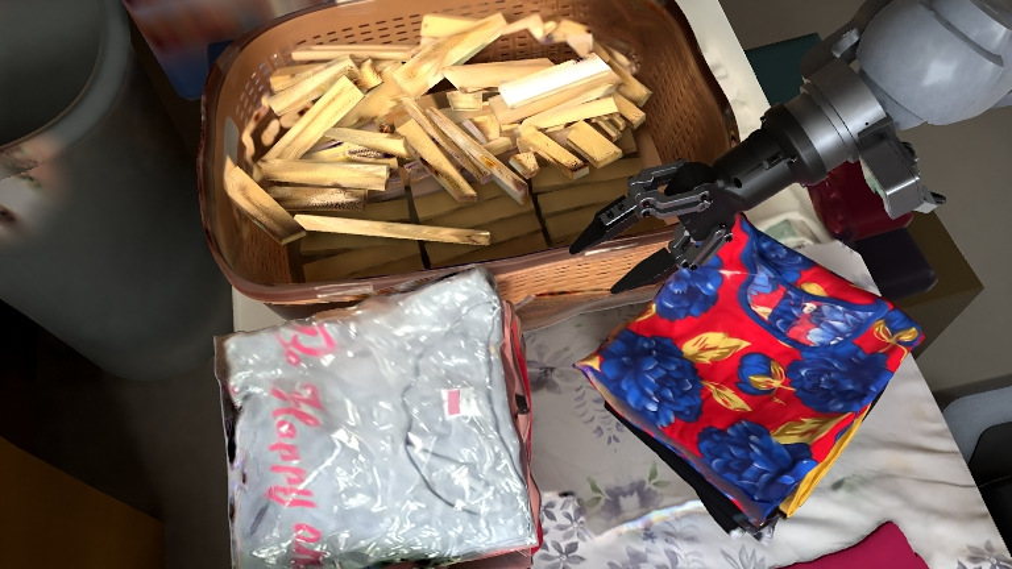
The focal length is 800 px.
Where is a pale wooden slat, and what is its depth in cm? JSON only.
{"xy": [564, 120], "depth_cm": 94.4}
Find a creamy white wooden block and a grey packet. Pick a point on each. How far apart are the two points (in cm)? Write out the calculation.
Creamy white wooden block: pixel (522, 86), depth ≈ 93.4 cm
Grey packet: pixel (334, 402), depth ≈ 69.2 cm
Offset across the image ≈ 37.5 cm
Depth offset = 93.4 - 69.2 = 24.2 cm
Distance = √(offset across the image² + depth offset²) = √(37.5² + 24.2²) = 44.6 cm
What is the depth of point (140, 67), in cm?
132.5
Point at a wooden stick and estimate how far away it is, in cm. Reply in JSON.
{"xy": [484, 235], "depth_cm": 88.7}
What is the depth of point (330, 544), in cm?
65.3
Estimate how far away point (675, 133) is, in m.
0.93
